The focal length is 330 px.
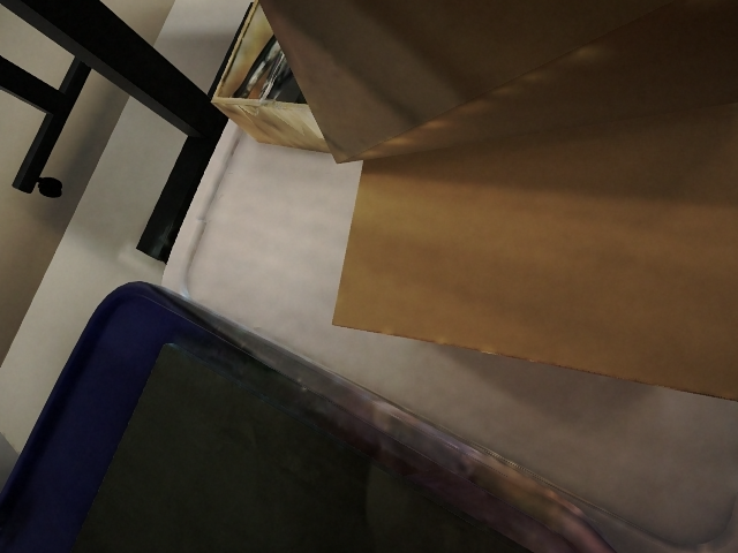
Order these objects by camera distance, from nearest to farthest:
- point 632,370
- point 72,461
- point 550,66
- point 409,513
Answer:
point 550,66 < point 632,370 < point 409,513 < point 72,461

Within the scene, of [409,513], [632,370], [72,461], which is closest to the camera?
[632,370]

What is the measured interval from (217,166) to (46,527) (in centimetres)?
33.9

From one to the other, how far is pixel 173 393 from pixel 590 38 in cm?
27.8

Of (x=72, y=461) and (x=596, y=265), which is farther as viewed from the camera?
(x=72, y=461)

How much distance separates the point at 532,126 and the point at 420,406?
0.577 feet

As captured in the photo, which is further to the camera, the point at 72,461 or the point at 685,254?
the point at 72,461

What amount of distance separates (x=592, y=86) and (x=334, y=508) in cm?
20.5

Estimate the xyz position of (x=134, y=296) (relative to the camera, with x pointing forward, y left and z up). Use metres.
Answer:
(0.287, 0.206, -0.018)

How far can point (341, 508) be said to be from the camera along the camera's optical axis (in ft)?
0.56

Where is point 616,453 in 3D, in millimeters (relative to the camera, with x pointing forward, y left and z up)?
(174, -132, -94)

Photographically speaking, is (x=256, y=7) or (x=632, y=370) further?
(x=256, y=7)

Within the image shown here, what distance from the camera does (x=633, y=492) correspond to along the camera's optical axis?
168 mm

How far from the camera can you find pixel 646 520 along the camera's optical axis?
0.537ft

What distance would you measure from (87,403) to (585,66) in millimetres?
387

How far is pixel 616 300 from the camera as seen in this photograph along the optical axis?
98mm

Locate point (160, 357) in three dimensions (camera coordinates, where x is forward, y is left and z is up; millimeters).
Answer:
(243, 155, -61)

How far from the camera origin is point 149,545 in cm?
20.7

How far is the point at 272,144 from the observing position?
32.3cm

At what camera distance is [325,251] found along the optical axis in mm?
273

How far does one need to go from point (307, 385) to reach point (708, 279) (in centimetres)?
18.5

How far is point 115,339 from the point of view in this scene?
28.6 centimetres

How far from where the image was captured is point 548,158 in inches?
4.54
